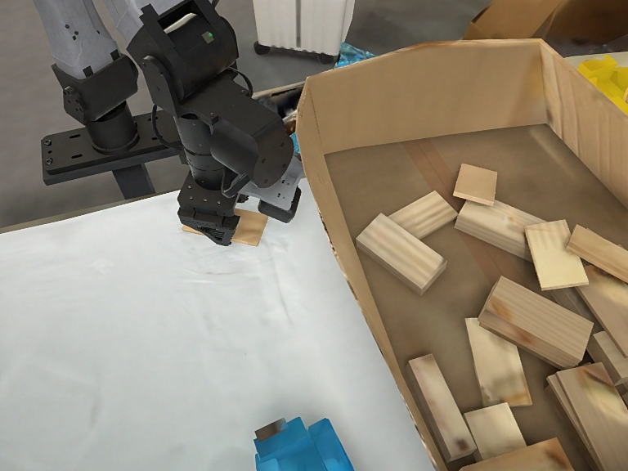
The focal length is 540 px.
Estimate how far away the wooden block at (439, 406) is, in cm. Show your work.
True size ≈ 9.9 cm
Edges: (418, 357), (462, 456)
Size in the image = √((462 − 418)² + (456 − 357)²) = 108 px
Depth = focal length × true size / size in the image = 540 × 9.9 / 108 = 49.5 cm
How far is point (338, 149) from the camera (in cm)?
73.9
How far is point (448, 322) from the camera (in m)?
0.594
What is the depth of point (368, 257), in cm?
64.3
